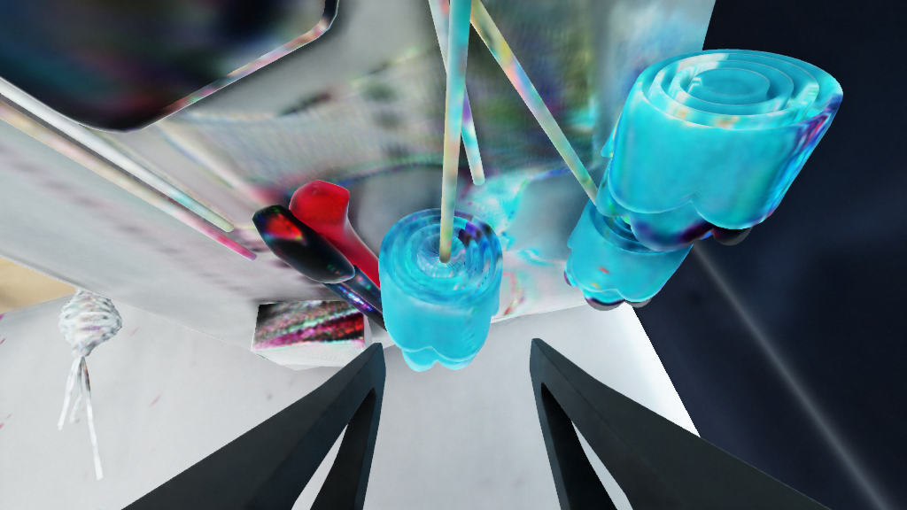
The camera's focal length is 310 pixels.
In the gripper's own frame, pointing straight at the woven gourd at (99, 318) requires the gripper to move down.
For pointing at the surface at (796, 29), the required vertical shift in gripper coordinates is up.
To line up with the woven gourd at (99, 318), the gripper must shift left.
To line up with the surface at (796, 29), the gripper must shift right.
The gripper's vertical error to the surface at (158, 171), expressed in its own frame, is 6.2 cm up.
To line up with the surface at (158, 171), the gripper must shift left.
